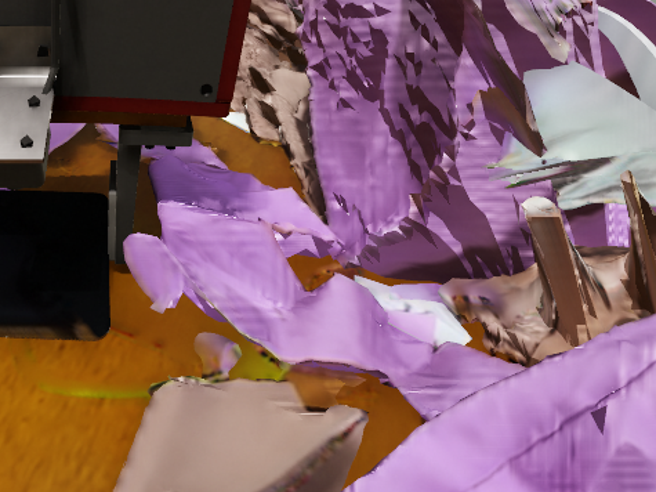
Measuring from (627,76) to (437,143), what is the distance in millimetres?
125

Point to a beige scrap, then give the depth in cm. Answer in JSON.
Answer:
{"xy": [227, 485], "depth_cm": 14.9}

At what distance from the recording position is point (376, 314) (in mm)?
225

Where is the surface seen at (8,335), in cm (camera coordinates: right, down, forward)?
(-11.7, 3.4, 15.8)

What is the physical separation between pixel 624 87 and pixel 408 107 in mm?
128

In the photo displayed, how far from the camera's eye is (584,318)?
0.692 ft

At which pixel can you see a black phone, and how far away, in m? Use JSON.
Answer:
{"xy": [13, 268], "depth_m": 0.176}

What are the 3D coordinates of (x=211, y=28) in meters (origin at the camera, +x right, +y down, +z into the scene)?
(-0.036, -0.071, 0.150)

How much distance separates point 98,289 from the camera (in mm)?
182

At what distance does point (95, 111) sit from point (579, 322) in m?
0.220

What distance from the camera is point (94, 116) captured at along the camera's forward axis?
0.159 meters

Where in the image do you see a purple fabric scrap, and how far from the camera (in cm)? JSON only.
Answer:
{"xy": [224, 237], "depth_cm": 19.6}

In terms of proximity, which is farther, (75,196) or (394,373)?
(75,196)

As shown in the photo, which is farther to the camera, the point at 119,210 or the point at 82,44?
the point at 119,210

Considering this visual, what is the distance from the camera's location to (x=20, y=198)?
0.208 meters

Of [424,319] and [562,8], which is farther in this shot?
[424,319]

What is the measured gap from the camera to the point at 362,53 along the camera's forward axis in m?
0.238

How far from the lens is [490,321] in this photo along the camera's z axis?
9.49 inches

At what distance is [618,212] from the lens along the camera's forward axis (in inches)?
12.39

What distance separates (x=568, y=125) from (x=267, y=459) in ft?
0.531
